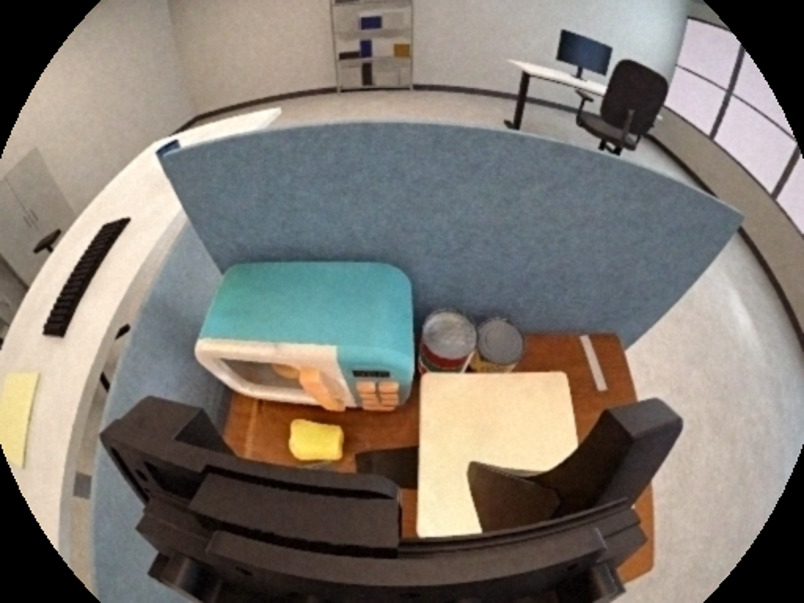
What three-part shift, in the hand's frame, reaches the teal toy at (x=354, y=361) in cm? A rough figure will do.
Left: 4 centimetres, up: 2 centimetres, forward: 9 centimetres.

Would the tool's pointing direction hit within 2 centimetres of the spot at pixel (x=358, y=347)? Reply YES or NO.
NO.

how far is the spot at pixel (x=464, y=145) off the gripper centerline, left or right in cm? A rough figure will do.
Right: 5 centimetres.

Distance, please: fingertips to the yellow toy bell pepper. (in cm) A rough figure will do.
Around 17 centimetres.

